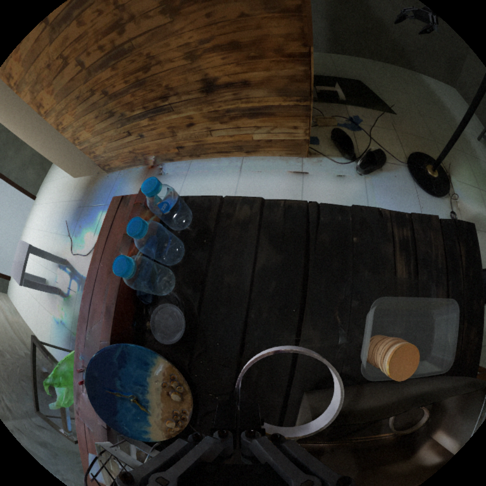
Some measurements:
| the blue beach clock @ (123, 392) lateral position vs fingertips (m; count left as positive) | +0.200 |
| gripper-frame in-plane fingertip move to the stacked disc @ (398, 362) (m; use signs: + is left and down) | (-0.181, +0.016) |
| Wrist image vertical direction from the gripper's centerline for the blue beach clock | down |
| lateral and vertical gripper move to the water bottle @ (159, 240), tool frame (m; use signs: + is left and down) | (+0.122, -0.141) |
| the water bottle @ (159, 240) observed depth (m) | 0.291 |
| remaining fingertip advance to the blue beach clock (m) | 0.120 |
